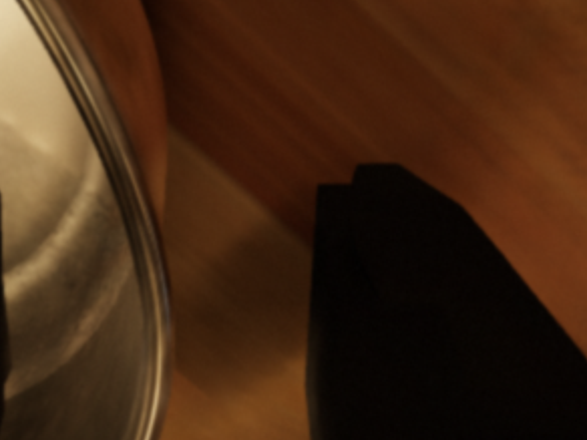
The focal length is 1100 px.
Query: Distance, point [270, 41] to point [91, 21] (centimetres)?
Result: Around 3.7 cm, point to point.
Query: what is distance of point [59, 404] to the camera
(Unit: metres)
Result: Roughly 0.141 m from the viewpoint.
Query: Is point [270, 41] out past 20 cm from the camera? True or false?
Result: False
